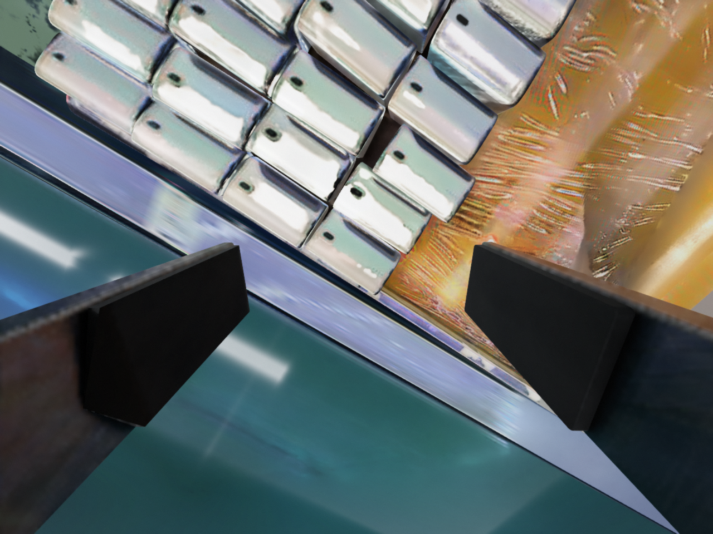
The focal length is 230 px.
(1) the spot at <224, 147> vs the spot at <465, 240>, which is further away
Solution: spot at <465, 240>
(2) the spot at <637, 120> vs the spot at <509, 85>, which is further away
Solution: spot at <637, 120>
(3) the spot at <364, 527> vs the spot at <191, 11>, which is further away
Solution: spot at <364, 527>
